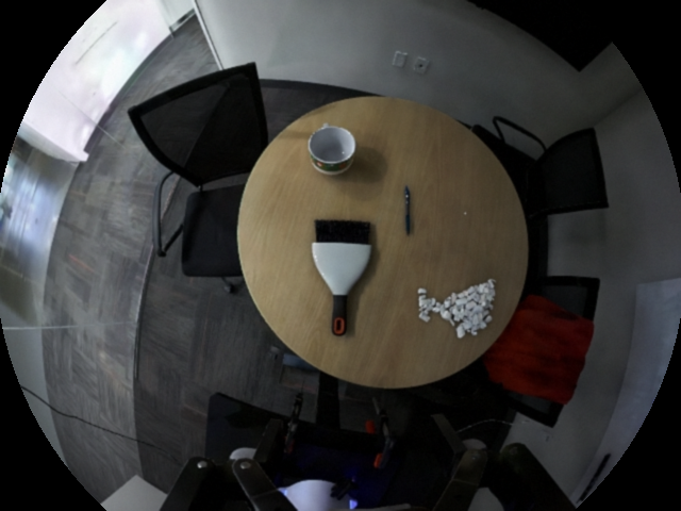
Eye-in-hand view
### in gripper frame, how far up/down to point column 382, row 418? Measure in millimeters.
down 266 millimeters

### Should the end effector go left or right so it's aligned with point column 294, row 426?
left

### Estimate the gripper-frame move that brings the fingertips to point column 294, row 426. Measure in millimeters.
left 100 millimeters, then down 217 millimeters, then forward 260 millimeters

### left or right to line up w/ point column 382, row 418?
right

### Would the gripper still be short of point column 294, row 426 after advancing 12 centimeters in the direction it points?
yep

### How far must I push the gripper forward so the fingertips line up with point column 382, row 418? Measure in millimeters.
352 millimeters

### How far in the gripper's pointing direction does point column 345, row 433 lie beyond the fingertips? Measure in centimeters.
30.3 centimeters

